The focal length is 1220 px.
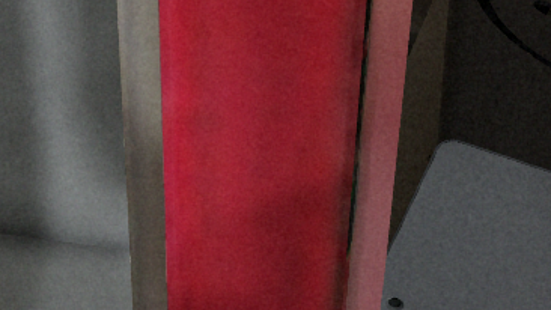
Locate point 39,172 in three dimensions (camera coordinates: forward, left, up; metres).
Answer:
(0.379, 0.074, -0.005)

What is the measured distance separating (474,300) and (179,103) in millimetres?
760

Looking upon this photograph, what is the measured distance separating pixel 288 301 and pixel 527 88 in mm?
748

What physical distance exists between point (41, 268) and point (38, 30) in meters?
0.080

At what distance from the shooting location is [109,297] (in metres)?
0.374

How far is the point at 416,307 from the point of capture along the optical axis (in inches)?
33.47

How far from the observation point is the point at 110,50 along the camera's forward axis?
13.69 inches

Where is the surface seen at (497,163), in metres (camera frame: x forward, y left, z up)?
(0.770, -0.138, -0.005)

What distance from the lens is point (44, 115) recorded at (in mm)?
365

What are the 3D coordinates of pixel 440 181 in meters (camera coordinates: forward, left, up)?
(0.784, -0.105, -0.017)

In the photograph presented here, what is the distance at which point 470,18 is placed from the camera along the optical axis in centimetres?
88.9

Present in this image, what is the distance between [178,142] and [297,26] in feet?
0.051

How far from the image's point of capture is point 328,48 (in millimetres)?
94

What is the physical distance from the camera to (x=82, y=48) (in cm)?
34.9

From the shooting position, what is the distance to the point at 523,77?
2.773ft

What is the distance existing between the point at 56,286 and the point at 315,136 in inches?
11.42

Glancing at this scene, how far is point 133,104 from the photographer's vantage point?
0.154m
